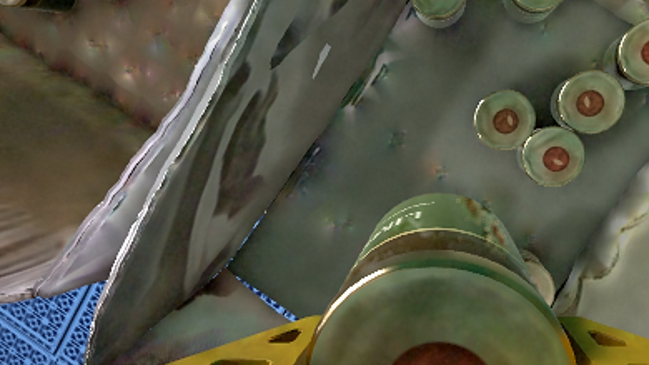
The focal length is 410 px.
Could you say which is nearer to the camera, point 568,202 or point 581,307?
point 581,307

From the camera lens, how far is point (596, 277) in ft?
1.021

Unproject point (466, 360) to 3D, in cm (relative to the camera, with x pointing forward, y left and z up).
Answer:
(6.7, -2.5, -3.1)

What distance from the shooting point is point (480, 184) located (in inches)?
14.68

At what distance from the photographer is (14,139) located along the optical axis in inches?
18.31

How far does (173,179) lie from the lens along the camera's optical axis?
23.2cm

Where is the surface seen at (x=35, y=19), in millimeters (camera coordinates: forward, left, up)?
(578, 339, 200)

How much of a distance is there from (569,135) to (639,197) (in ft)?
0.317

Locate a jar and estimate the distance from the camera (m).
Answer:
(403,330), 0.069 m

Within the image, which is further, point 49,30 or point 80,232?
point 49,30

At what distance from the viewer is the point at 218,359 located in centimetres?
8.0

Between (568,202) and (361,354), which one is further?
(568,202)

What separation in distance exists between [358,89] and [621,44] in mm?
227

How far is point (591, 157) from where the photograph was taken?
332 millimetres

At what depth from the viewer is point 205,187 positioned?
27.2cm

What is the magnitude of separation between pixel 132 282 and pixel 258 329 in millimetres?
161

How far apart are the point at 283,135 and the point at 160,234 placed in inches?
4.51

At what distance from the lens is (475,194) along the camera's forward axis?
37.6 centimetres
